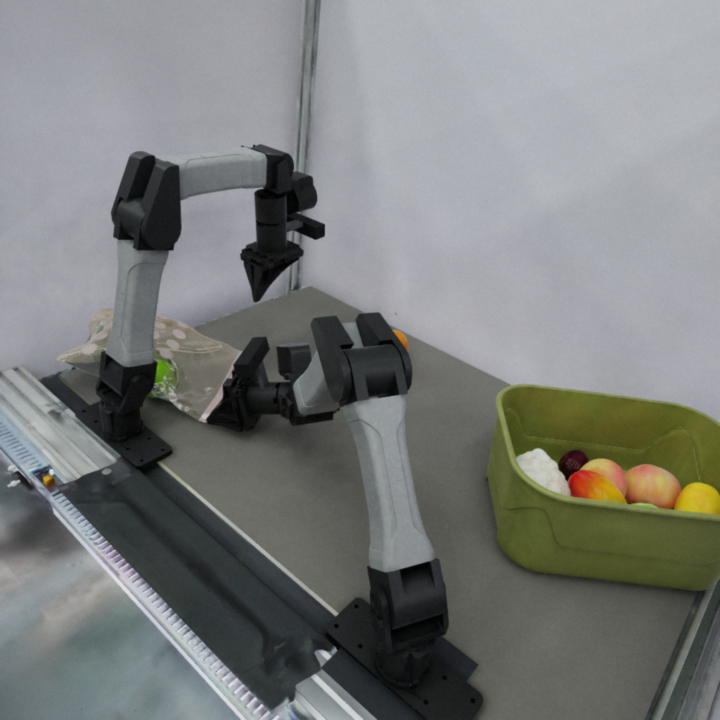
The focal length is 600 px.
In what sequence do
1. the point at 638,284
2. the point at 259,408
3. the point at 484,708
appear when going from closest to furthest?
the point at 484,708, the point at 259,408, the point at 638,284

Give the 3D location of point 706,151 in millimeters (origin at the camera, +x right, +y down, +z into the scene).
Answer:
(553, -333, 952)

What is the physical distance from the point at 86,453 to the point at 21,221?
437 millimetres

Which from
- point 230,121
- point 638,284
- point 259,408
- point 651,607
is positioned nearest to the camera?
point 651,607

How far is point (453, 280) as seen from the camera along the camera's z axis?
134.5 centimetres

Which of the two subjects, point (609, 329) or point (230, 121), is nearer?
point (609, 329)

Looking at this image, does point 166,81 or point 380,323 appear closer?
point 380,323

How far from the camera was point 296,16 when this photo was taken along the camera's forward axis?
4.359ft

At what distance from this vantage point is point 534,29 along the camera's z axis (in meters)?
1.057

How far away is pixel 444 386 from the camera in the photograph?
1.295 metres

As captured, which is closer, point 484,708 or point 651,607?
point 484,708

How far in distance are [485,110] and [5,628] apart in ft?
3.762

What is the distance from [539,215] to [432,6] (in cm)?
45.9

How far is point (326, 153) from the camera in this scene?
1.462m

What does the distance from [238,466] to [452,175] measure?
0.740 metres

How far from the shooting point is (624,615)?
840 mm

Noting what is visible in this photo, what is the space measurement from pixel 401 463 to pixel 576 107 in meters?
0.752

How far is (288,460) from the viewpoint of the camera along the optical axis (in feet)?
3.393

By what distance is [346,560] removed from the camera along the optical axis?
2.844 ft

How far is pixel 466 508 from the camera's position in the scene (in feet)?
3.234

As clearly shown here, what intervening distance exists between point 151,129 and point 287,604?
3.042 feet

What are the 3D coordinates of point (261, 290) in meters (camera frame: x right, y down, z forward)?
(-0.190, -0.134, 1.153)

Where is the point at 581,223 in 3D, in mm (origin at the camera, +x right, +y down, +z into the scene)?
(416, -256, 1117)
